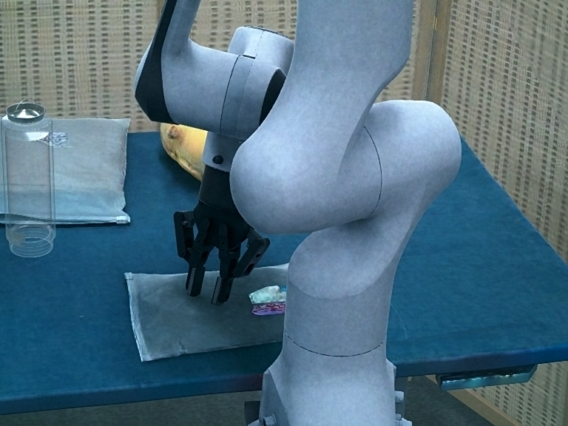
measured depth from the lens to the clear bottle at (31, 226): 6.0 ft
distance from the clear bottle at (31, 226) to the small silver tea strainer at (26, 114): 0.5 ft
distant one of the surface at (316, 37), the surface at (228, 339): the surface at (228, 339)
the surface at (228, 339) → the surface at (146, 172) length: 1.6 ft
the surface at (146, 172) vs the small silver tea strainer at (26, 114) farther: the surface at (146, 172)
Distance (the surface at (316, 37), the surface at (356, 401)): 1.3 ft
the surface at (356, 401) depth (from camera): 4.7 ft
